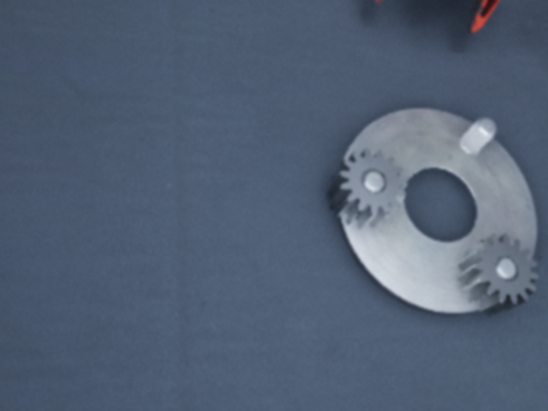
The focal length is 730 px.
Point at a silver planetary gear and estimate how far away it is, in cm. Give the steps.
Location: (482, 262)
Endpoints: (480, 242), (513, 307)
Size in pixels = sqrt((513 - 480)**2 + (307 - 242)**2) = 73 px
Actual size ~ 4.1 cm
Distance from the camera = focal length * actual size / size in pixels = 730 * 4.1 / 73 = 41.0 cm
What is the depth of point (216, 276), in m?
0.405
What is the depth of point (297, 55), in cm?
49.3
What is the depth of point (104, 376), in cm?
36.3
